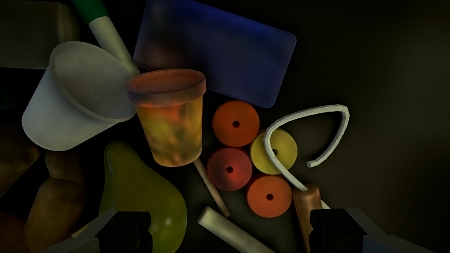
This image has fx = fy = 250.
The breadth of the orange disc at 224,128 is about 35 millimetres.
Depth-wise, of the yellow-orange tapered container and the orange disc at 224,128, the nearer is the yellow-orange tapered container.
